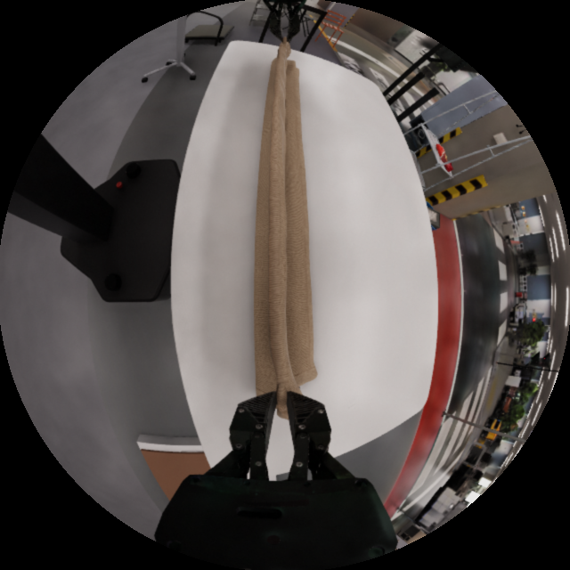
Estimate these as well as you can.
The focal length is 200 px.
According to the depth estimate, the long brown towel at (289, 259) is 272 millimeters from the camera.
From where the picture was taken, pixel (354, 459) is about 1241 millimeters away.
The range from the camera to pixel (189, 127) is 946 millimeters.
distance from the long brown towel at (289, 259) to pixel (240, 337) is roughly 127 millimeters
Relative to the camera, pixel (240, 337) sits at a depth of 260 millimeters.
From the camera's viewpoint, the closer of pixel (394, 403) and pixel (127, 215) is pixel (394, 403).
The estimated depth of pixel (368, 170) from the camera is 355 millimeters.
